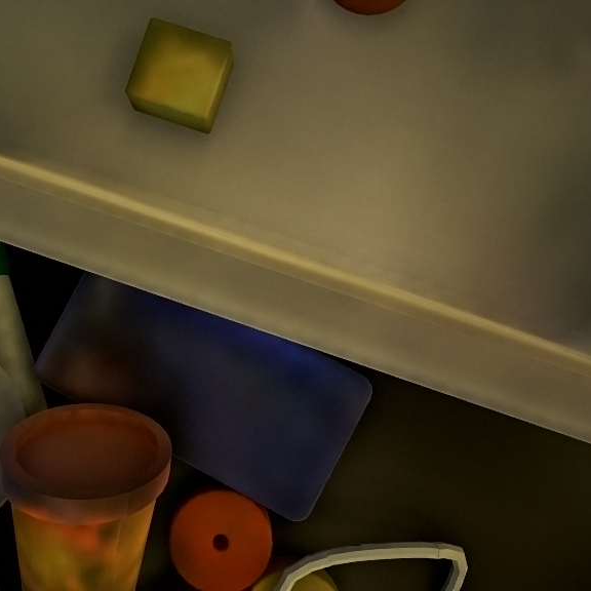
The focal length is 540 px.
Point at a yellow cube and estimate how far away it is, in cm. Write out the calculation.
Position in the image: (161, 72)
Opposite edges: (135, 60), (225, 90)
Size in the image = sqrt((225 - 135)**2 + (90 - 60)**2) = 95 px
Actual size ~ 3.3 cm
Distance from the camera = focal length * actual size / size in the image = 540 * 3.3 / 95 = 18.8 cm
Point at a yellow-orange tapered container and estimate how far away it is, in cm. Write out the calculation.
Position in the image: (81, 460)
Opposite edges: (6, 497), (158, 497)
Size in the image = 158 - 6 = 152 px
Actual size ~ 4.0 cm
Distance from the camera = focal length * actual size / size in the image = 540 * 4.0 / 152 = 14.2 cm
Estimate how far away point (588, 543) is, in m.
0.19
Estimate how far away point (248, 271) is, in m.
0.10
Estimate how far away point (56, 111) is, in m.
0.20
